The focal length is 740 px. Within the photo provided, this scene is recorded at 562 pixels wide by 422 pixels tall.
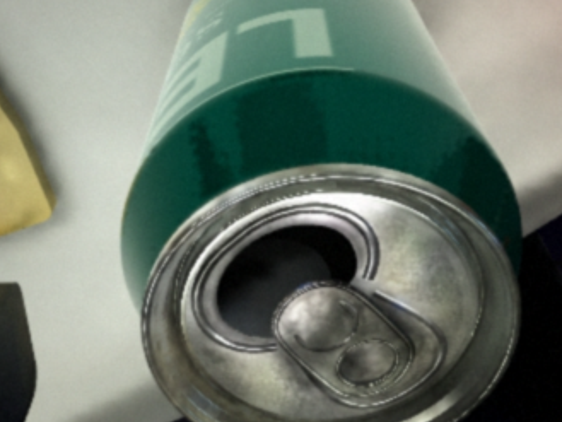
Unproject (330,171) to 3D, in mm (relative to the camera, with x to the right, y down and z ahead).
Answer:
(6, -5, 92)

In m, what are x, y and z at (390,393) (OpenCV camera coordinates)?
(0.017, 0.029, 0.118)

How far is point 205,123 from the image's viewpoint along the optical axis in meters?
0.104

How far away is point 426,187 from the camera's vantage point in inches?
3.69

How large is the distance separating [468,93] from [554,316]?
175mm

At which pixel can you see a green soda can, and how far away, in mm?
(364, 279), 106 mm

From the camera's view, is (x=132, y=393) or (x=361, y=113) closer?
(x=361, y=113)

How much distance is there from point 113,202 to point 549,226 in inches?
40.11

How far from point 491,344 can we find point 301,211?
0.036m

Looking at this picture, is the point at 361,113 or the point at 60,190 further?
the point at 60,190

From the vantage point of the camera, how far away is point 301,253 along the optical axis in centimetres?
12.3

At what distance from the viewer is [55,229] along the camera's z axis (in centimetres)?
24.0

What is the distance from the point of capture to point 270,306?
0.372 ft

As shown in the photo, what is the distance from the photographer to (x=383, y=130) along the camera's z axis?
0.100 m

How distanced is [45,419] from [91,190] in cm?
10.6

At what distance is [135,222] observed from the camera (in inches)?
4.35

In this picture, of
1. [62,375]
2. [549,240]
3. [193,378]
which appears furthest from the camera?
[549,240]

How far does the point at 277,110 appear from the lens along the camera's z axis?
10.1cm
